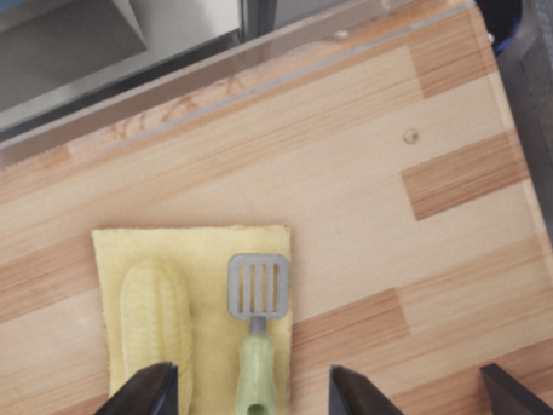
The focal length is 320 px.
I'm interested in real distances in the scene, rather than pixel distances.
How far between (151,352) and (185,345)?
1.7cm

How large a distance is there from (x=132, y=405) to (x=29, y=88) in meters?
0.539

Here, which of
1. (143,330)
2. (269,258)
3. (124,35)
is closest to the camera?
(143,330)

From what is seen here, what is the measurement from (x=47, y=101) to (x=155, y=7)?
0.719 ft

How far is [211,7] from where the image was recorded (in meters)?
0.498

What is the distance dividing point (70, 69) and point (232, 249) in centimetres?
44.6

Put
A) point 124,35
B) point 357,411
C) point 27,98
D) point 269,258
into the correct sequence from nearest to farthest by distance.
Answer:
point 357,411 < point 269,258 < point 124,35 < point 27,98

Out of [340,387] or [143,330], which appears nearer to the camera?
[340,387]

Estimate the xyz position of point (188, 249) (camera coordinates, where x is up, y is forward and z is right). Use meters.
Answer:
(-0.023, 0.174, -0.049)

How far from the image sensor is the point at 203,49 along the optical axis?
0.685 meters

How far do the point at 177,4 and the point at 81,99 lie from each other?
327mm

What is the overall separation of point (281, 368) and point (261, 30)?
45.7cm

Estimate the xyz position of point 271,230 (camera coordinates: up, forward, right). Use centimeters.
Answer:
(-1.3, 17.5, -0.3)

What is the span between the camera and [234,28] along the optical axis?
0.502m

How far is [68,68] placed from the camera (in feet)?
1.461

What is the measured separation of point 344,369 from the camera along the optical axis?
106mm

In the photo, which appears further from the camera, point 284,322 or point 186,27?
point 186,27

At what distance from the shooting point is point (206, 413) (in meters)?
0.176

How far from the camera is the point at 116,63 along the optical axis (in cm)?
49.0

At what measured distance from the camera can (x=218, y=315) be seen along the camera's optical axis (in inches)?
7.08

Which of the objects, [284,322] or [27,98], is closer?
[284,322]

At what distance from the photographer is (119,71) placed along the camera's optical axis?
1.611 feet

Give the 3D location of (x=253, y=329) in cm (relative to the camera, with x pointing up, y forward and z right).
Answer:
(-6.5, 16.8, -1.3)
